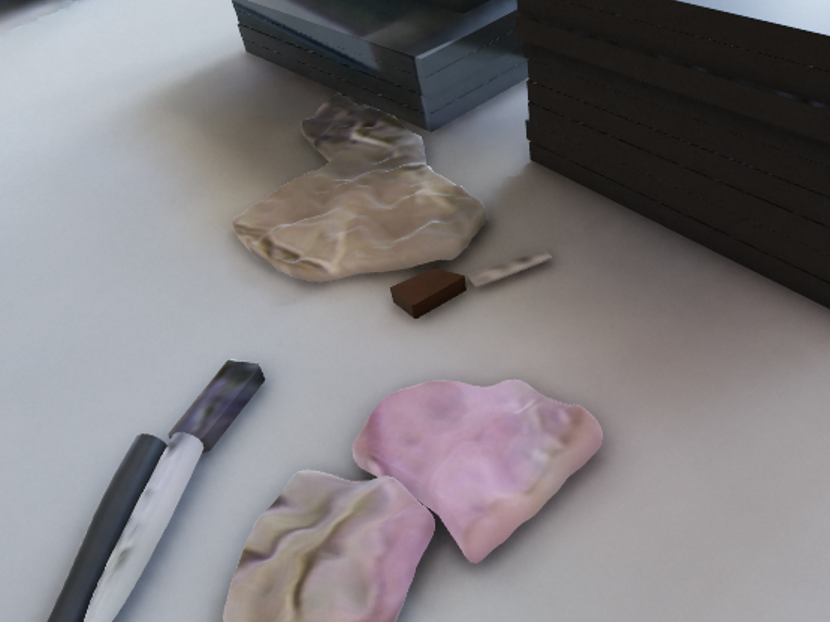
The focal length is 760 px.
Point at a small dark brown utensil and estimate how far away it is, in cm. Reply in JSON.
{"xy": [434, 295], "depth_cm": 50.5}
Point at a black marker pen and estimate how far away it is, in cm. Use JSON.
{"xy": [74, 603], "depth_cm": 37.5}
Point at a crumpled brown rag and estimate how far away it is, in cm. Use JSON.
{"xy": [353, 228], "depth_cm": 57.6}
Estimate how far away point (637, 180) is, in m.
0.53
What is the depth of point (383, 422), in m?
0.42
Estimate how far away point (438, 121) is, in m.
0.69
